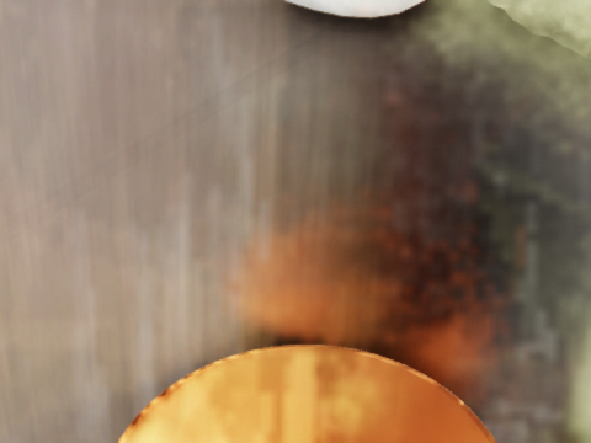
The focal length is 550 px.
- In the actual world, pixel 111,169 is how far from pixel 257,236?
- 41 millimeters
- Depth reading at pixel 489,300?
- 129 millimeters
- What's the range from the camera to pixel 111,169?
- 138 millimeters
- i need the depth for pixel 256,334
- 144 millimeters
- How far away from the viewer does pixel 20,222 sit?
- 148 millimeters
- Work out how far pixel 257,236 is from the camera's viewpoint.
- 136 millimeters
